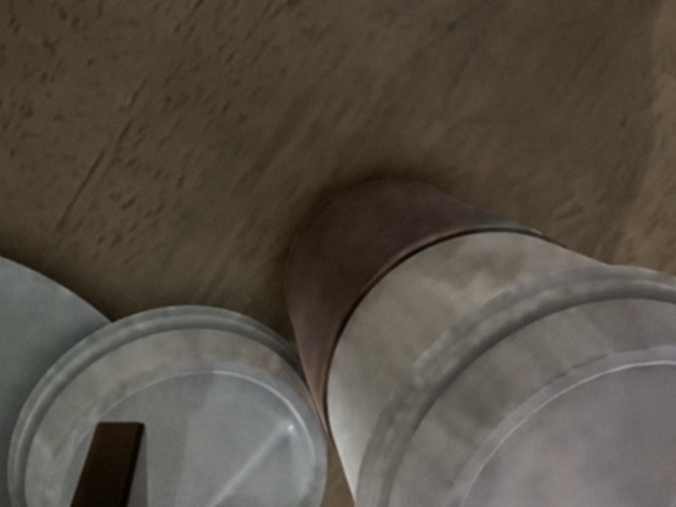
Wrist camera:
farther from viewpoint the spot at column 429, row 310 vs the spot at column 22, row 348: The spot at column 22, row 348
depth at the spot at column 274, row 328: 30.5 cm
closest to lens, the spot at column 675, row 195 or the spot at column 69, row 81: The spot at column 69, row 81
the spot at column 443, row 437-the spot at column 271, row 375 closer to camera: The spot at column 443, row 437
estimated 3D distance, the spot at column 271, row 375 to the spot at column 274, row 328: 3.7 cm
